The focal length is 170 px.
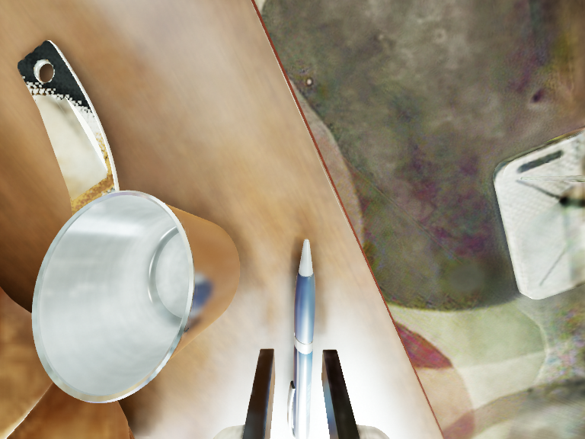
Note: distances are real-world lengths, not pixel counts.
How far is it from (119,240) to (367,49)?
0.581 meters

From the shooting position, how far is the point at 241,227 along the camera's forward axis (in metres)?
0.081

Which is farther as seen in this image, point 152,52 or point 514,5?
point 514,5

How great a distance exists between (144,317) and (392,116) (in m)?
0.570

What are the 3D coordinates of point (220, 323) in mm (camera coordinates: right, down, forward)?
(-40, 58, 95)

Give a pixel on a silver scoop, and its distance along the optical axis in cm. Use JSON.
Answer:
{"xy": [94, 324], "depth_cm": 5.7}

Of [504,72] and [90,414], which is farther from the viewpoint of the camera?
[504,72]

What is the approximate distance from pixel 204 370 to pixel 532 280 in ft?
2.906

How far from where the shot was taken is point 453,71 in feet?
1.343

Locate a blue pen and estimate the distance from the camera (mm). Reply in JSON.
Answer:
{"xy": [307, 313], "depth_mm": 79}

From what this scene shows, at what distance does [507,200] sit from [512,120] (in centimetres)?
20.2

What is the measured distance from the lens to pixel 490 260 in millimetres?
529

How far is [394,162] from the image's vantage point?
0.461 meters

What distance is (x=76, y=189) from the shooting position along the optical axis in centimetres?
5.6

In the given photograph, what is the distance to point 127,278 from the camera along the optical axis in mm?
70

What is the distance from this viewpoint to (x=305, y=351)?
8.5 centimetres

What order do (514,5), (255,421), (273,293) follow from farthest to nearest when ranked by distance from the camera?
(514,5) > (273,293) > (255,421)

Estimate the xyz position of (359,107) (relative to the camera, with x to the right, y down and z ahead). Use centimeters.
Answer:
(16.8, -28.4, 43.0)

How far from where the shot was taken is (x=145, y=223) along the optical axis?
68mm
